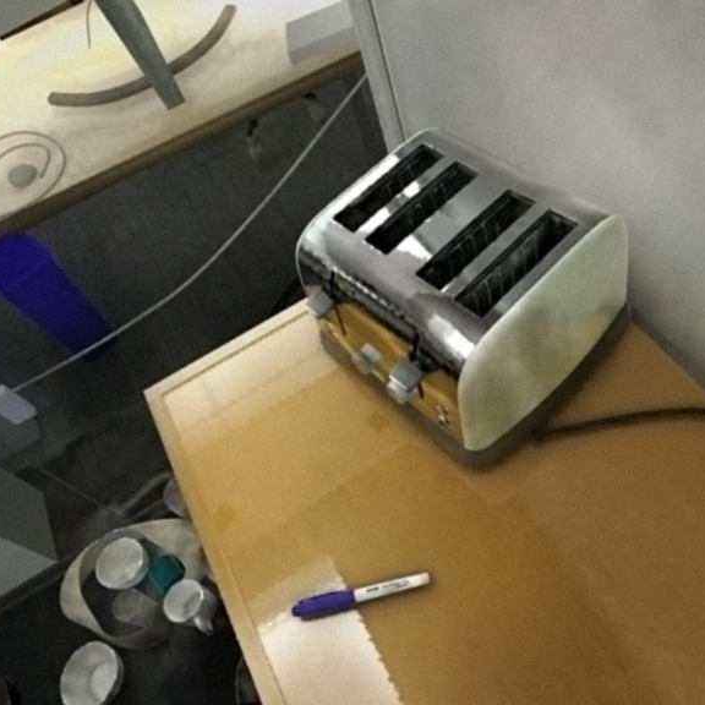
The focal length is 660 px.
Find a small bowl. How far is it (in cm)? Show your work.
Location: (126, 566)
Edges: (96, 563), (148, 563)
Size in the image = 148 − 96 = 52 px
Actual size ≈ 12.3 cm
Distance from the camera = focal length × actual size / size in the image = 660 × 12.3 / 52 = 156.1 cm
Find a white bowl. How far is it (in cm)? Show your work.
Location: (97, 686)
Edges: (62, 673), (123, 673)
Size in the image = 123 − 62 = 61 px
Actual size ≈ 13.7 cm
Distance from the camera = focal length × actual size / size in the image = 660 × 13.7 / 61 = 148.2 cm
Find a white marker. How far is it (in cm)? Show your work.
Location: (403, 585)
Edges: (355, 596), (429, 577)
Size in the image = √((429 − 355)² + (596 − 577)²) = 76 px
Actual size ≈ 7.3 cm
Distance from the camera = focal length × actual size / size in the image = 660 × 7.3 / 76 = 63.4 cm
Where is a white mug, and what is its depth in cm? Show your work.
Location: (198, 600)
Edges: (166, 594), (215, 613)
Size in the image = √((215 − 166)² + (613 − 594)²) = 53 px
Actual size ≈ 11.8 cm
Distance from the camera = focal length × actual size / size in the image = 660 × 11.8 / 53 = 146.9 cm
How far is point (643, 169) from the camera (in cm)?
65.3
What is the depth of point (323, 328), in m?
0.779
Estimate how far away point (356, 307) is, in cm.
65.1
